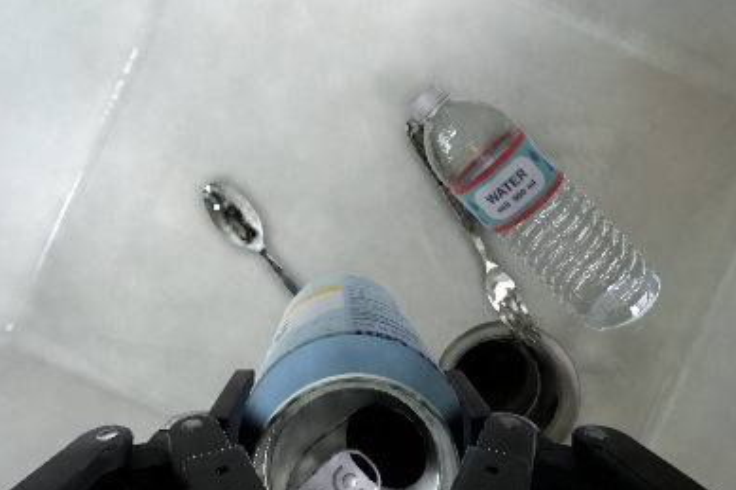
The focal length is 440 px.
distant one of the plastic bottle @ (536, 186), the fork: the fork
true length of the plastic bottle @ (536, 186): 185 millimeters
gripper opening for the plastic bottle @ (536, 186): 57 millimeters
